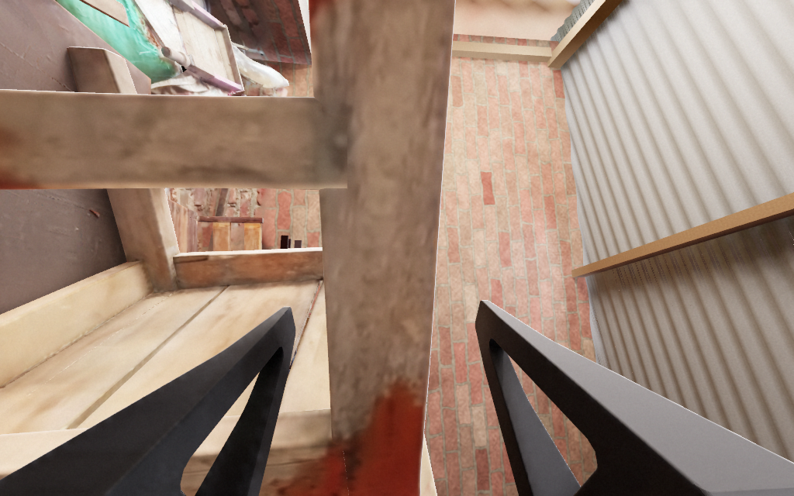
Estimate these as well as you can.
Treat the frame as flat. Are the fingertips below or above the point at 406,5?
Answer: below
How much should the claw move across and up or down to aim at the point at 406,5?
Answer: right: 0.7cm; up: 9.7cm
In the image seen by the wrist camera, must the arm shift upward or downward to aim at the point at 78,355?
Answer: down
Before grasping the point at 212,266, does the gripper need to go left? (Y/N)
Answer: Y
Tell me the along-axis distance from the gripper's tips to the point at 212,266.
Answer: 19.5cm
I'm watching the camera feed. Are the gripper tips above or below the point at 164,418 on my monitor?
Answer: above
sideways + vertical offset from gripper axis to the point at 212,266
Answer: left: 19.9cm; down: 10.2cm
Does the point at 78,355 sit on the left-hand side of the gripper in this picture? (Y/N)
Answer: Y
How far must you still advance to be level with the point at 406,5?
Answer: 0.7cm
